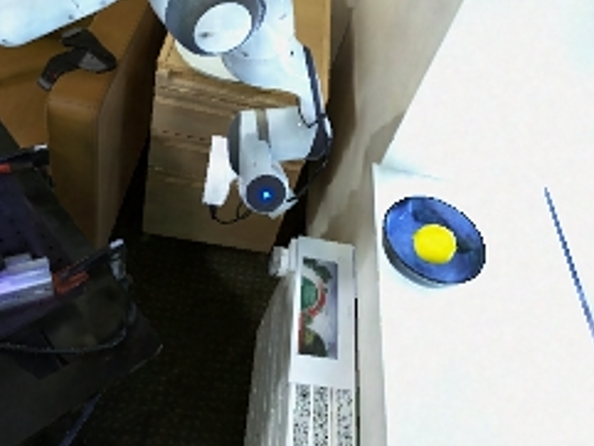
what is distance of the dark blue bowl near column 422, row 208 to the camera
Looks like 106.0 centimetres.
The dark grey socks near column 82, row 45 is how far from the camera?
It's roughly 124.6 centimetres from the lens.
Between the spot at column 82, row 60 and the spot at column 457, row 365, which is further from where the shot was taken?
The spot at column 82, row 60 is further.
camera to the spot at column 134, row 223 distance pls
Approximately 184.5 centimetres.
